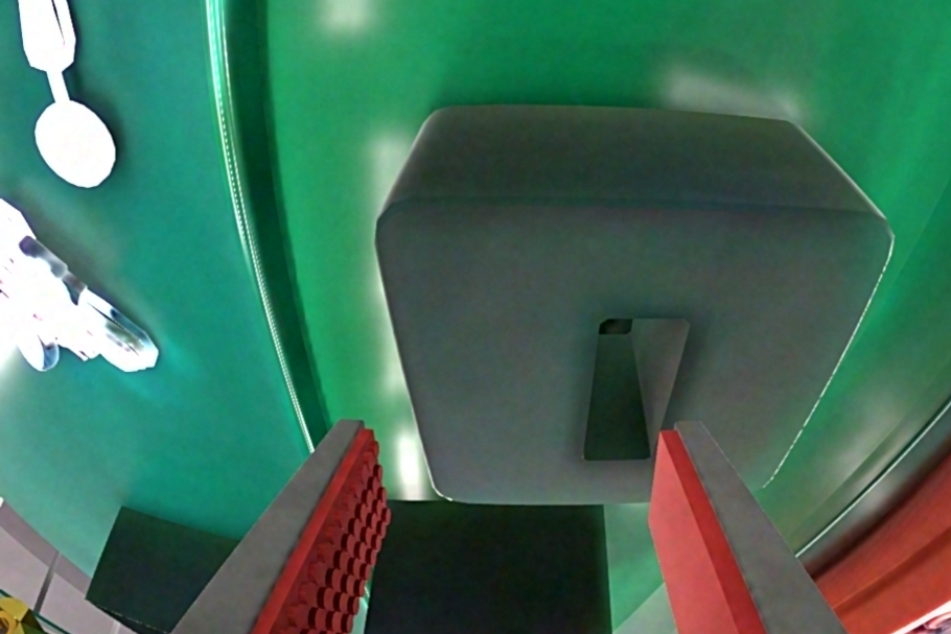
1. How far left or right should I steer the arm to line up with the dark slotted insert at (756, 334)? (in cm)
Right: 5.1cm
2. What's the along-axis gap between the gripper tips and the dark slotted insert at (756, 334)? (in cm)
2.1cm
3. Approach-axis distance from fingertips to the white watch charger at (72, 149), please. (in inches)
1.2in
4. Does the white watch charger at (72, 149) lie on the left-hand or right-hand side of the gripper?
Left
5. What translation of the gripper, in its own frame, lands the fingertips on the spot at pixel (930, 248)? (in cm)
Right: 14.2cm; up: 3.1cm; forward: 7.0cm
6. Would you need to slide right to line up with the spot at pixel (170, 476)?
No
